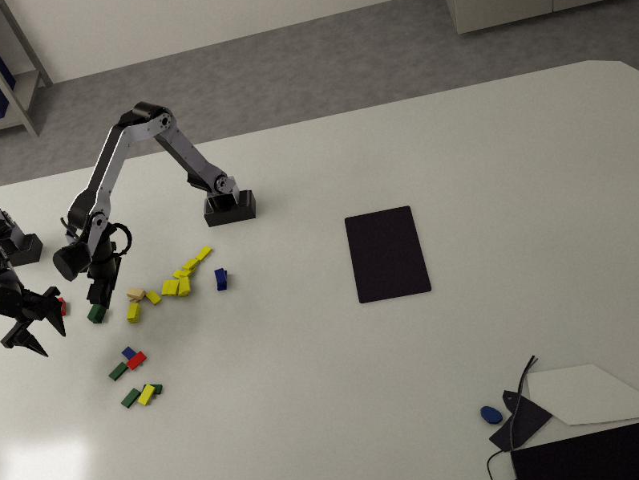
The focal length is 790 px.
So is the black bracket near (525,429) further from the camera than 9.6 feet, would you say?

No

I'd like to know which is nearer the camera: the white paper sheet near (568,400) or the mat near (383,269).

The white paper sheet

Where along the depth axis is the spot at (143,408), counting from the camera? Give it in feet. A rough figure will do. Spell it out.

Five feet

camera to the spot at (508,323) distance pls
Give it in feet. A rough figure will do. Spell it out.

Five feet

